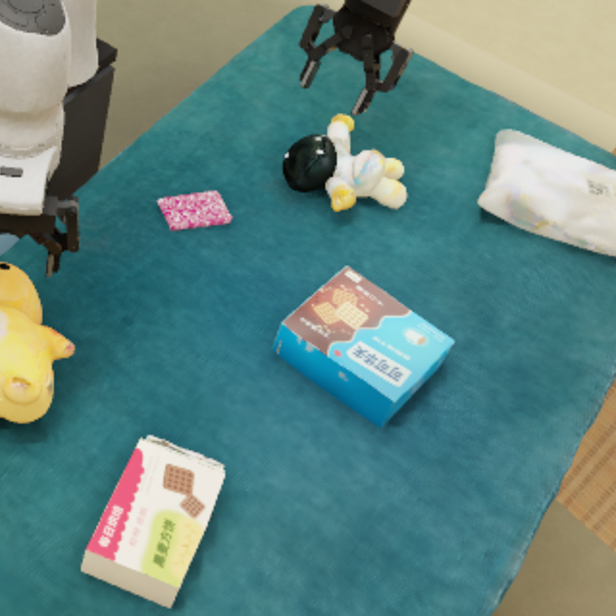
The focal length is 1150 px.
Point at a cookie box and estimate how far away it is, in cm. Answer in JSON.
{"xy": [368, 359], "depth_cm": 135.6}
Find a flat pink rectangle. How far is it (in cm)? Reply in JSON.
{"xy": [183, 212], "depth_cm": 154.0}
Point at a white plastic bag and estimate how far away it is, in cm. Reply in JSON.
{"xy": [538, 179], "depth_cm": 164.2}
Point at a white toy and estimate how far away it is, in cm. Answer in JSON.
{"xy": [305, 156], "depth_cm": 156.8}
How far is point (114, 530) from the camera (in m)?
1.162
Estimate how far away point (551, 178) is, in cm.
164.9
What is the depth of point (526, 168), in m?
1.662
